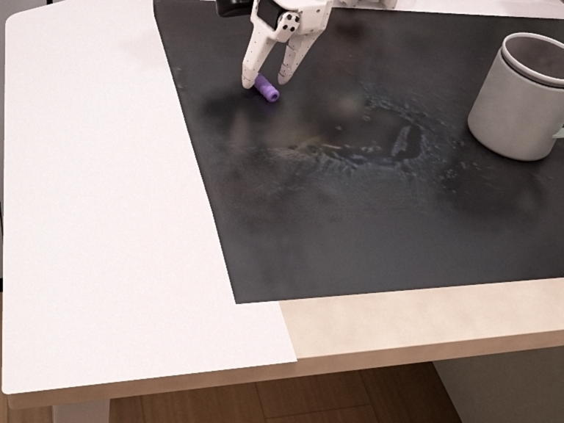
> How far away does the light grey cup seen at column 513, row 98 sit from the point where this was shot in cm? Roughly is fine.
roughly 69 centimeters
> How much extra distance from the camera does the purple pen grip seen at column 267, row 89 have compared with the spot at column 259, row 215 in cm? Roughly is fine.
roughly 12 centimeters
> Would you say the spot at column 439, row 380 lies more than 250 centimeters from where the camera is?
no
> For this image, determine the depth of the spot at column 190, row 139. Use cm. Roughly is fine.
roughly 65 centimeters
